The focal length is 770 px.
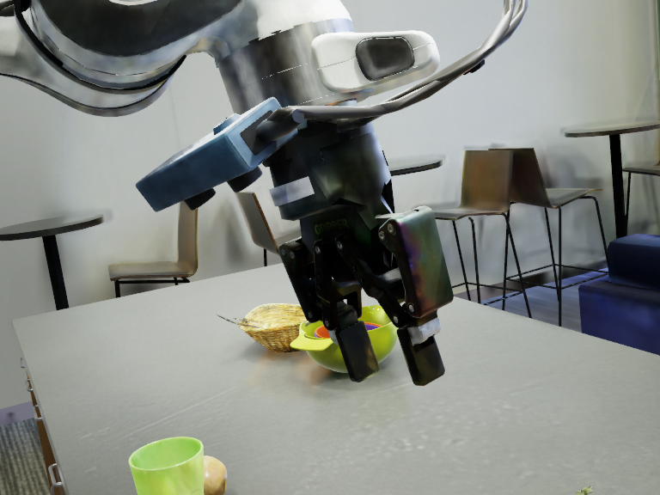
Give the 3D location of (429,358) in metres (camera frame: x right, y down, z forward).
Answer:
(0.060, 0.067, 0.463)

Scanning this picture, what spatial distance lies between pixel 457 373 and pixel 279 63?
101.1 cm

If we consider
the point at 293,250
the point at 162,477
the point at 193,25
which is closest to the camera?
the point at 193,25

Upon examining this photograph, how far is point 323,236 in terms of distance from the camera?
1.616 ft

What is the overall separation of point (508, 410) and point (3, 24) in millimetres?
922

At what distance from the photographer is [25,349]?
190.0cm

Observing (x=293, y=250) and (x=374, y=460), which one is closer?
(x=293, y=250)

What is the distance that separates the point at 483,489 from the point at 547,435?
6.80 inches

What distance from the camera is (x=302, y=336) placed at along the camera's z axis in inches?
54.93

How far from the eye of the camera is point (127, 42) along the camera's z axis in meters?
0.406

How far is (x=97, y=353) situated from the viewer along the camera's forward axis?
5.839 ft

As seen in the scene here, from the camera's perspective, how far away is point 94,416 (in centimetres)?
137.7

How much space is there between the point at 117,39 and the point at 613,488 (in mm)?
787

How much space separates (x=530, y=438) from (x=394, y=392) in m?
0.292

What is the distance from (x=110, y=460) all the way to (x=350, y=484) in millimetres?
401

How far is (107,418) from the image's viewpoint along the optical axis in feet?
4.464

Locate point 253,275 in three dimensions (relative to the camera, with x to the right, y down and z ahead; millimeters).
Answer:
(-244, 89, 2448)

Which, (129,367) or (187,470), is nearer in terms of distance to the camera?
(187,470)

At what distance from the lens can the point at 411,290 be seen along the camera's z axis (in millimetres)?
433

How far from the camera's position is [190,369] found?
1.572 meters

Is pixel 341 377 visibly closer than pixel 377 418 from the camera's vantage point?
No

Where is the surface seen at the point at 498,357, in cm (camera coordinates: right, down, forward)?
(30.9, 20.2, 141.2)

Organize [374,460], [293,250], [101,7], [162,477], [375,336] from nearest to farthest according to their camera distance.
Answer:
[101,7] → [293,250] → [162,477] → [374,460] → [375,336]
